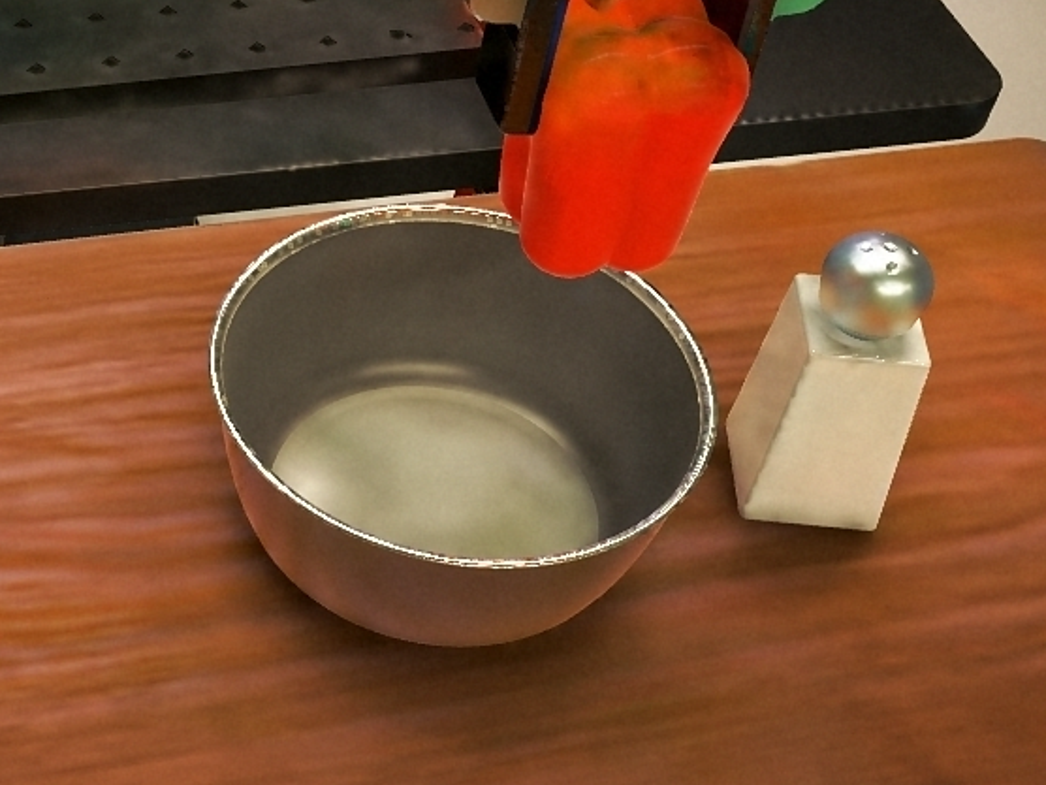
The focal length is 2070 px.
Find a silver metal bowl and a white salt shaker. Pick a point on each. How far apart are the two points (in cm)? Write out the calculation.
Silver metal bowl: at (396, 433), depth ≈ 53.2 cm
White salt shaker: at (806, 394), depth ≈ 49.1 cm
Difference in the image plane ≈ 9.5 cm
Depth difference = 53.2 - 49.1 = 4.1 cm
Distance = √(difference in the image plane² + depth difference²) = √(9.5² + 4.1²) = 10.3 cm
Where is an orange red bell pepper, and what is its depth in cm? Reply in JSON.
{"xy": [614, 134], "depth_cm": 41.0}
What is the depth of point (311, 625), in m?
0.489
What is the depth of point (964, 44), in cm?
75.7
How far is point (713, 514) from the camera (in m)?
0.522
